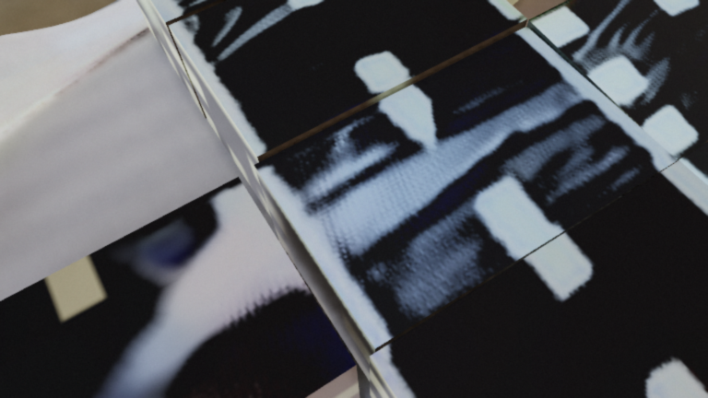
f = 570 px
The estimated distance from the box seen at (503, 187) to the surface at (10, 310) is 28.1 centimetres.
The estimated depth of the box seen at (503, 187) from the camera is 33.3 centimetres.
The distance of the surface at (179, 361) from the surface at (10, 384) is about 8.5 centimetres.
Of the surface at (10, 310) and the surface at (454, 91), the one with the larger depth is the surface at (454, 91).
